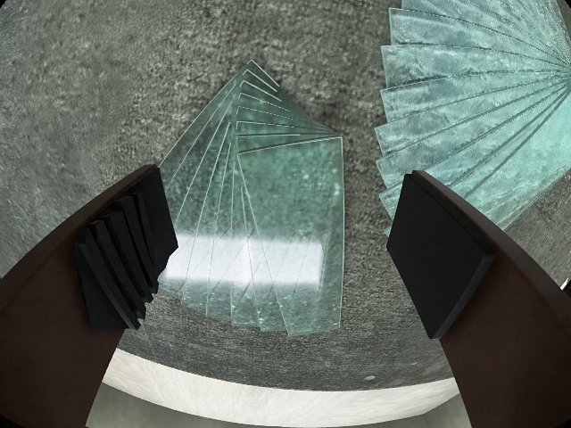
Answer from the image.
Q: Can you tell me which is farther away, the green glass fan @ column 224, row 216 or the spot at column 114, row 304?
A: green glass fan @ column 224, row 216
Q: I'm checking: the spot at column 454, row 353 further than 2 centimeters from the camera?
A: yes
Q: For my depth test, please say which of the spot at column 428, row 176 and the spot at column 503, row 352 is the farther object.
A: spot at column 428, row 176
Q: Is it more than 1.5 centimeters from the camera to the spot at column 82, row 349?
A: yes
